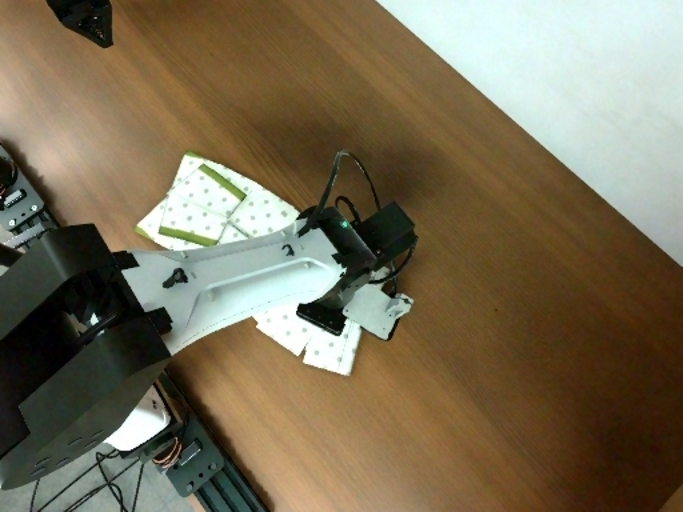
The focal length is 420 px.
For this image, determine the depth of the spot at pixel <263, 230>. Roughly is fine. As far as I can tell, the spot at pixel <263, 230> is 0.69 m from the camera.
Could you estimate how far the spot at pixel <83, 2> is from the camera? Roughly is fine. The spot at pixel <83, 2> sits 0.52 m from the camera.
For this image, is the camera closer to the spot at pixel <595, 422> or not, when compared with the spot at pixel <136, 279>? No
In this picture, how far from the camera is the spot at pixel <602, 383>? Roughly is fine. The camera is separated from the spot at pixel <602, 383> by 0.63 m.
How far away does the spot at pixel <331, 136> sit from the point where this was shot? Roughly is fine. From the viewpoint of this photo, the spot at pixel <331, 136> is 0.76 m away.
